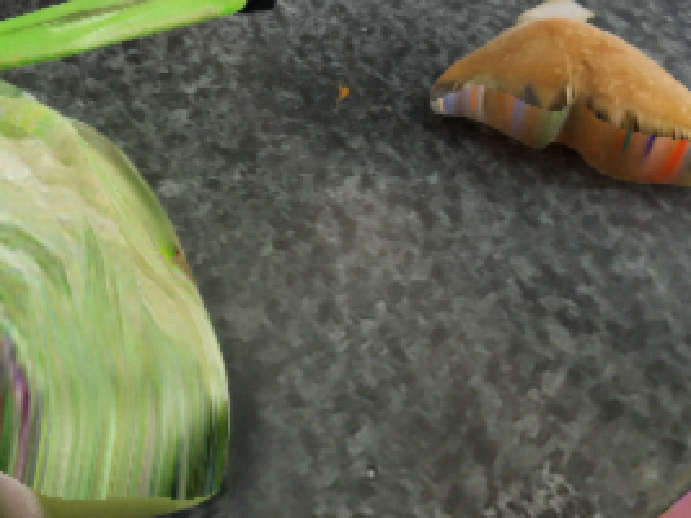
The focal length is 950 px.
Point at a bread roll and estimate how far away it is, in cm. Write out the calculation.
Position in the image: (627, 91)
Edge pixels: (573, 147), (613, 36)
Apparent span = sqrt((613 - 573)**2 + (147 - 36)**2) = 118 px
True span ~ 6.2 cm
Depth = focal length * true span / apparent span = 950 * 6.2 / 118 = 49.9 cm
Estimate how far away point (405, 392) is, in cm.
40.5
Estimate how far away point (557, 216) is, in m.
0.478
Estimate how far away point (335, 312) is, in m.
0.428
